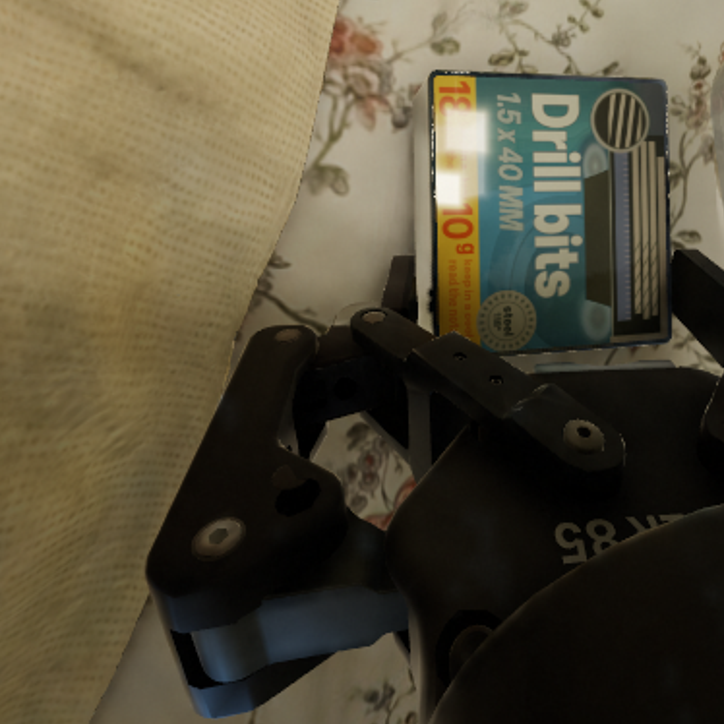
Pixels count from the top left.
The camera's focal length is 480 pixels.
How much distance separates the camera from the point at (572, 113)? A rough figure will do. 13 cm
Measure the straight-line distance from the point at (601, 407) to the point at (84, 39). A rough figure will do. 14 cm
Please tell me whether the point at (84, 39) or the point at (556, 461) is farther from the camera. the point at (84, 39)
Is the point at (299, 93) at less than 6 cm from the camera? no
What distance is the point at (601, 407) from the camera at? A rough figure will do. 8 cm
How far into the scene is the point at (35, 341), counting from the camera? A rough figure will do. 13 cm
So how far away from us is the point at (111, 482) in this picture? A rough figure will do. 17 cm
